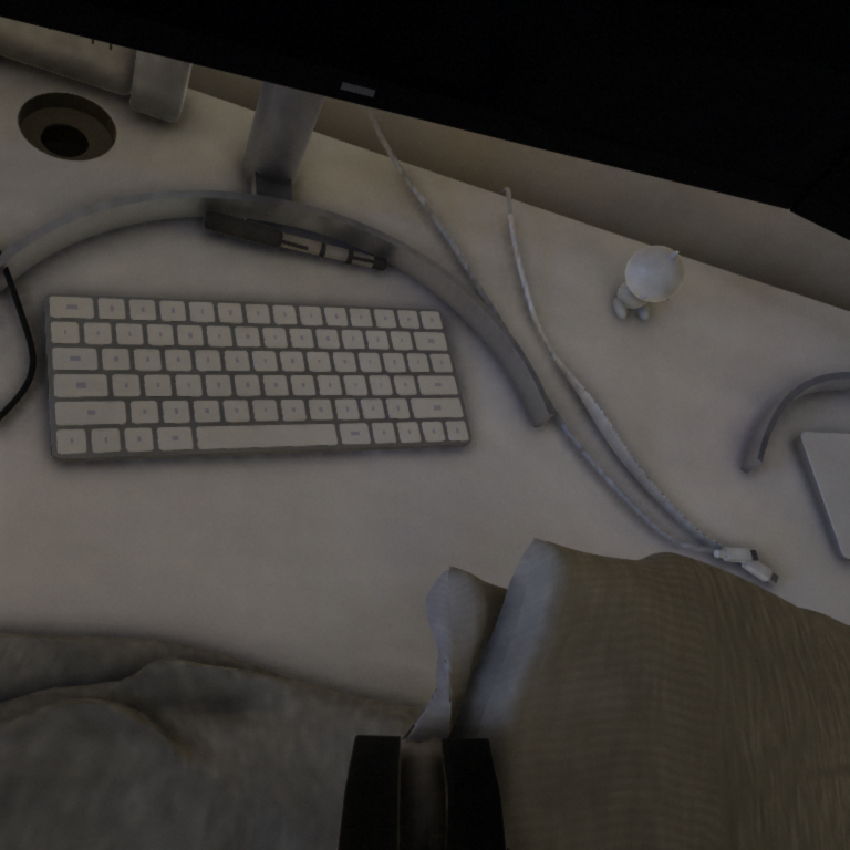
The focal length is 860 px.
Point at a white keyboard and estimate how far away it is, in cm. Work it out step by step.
Pixel: (151, 368)
Edge pixels: (47, 378), (453, 363)
Span in the image = sqrt((453 - 47)^2 + (378 - 363)^2) = 406 px
True span ≈ 27.5 cm
Depth = focal length * true span / span in the image = 860 * 27.5 / 406 = 58.3 cm
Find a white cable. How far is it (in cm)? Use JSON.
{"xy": [595, 413], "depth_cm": 67.0}
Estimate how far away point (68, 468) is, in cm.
50.4
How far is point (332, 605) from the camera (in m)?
0.526
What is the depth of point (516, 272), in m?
0.724
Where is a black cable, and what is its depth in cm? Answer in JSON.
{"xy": [30, 377], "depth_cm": 50.9}
